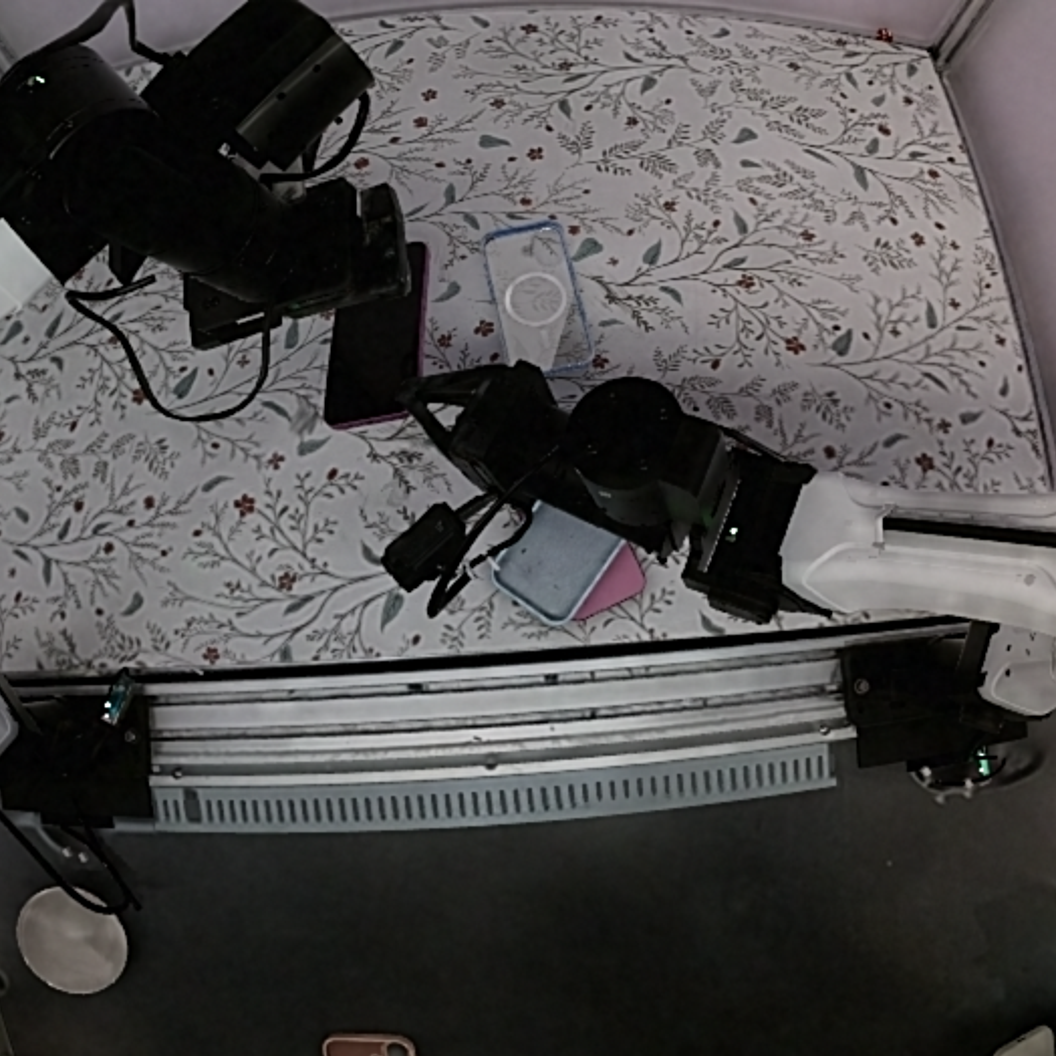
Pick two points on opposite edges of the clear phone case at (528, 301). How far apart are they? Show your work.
True size ~ 7.6 cm
Opposite edges: (493, 309), (578, 290)
Size in the image = sqrt((578 - 493)**2 + (309 - 290)**2) = 87 px
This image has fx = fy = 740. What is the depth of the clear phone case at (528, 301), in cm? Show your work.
Depth = focal length * true size / size in the image = 740 * 7.6 / 87 = 64.6 cm
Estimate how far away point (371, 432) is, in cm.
58.8
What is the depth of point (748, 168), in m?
0.668
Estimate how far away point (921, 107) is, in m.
0.715
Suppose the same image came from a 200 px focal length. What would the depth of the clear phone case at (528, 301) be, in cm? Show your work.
Depth = focal length * true size / size in the image = 200 * 7.6 / 87 = 17.5 cm
